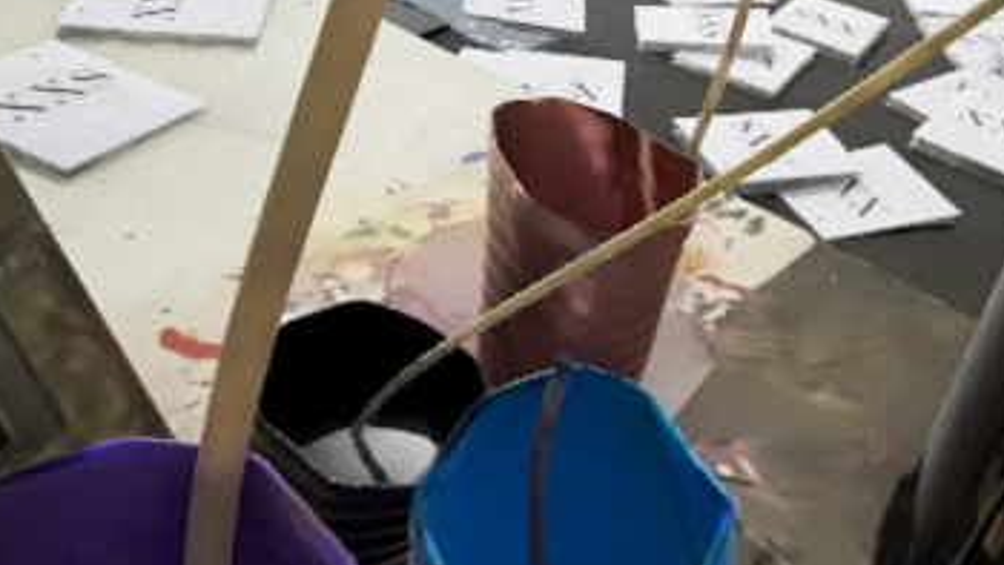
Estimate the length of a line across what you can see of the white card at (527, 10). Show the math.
True span ≈ 10.8 cm
Edges: (464, 0), (584, 19)
Span in pixels = √((584 - 464)² + (19 - 0)²) = 121 px
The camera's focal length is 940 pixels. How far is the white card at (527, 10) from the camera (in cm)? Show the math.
Distance from the camera = focal length × true span / span in pixels = 940 × 10.8 / 121 = 83.9 cm
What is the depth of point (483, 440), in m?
0.218
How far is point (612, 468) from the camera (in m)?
0.244
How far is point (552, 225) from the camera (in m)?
0.296
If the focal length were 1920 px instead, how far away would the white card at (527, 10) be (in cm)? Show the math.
Distance from the camera = focal length × true span / span in pixels = 1920 × 10.8 / 121 = 171.4 cm
